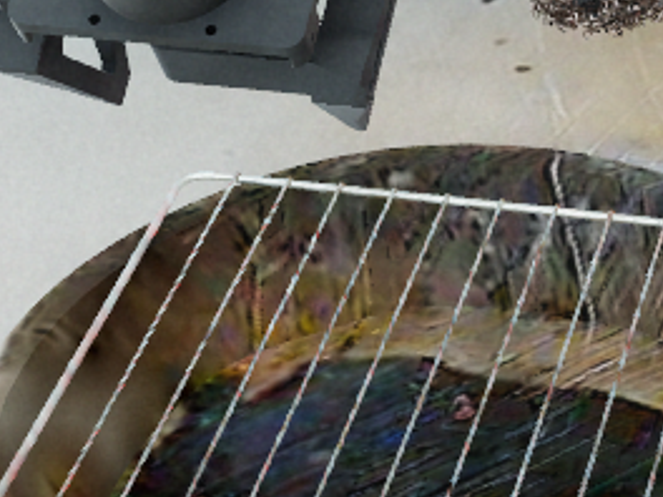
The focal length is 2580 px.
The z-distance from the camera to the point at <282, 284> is 1137 mm.
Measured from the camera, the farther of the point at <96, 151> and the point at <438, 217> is the point at <96, 151>.
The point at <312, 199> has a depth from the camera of 1135 mm.
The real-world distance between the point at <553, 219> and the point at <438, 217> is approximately 64 mm.
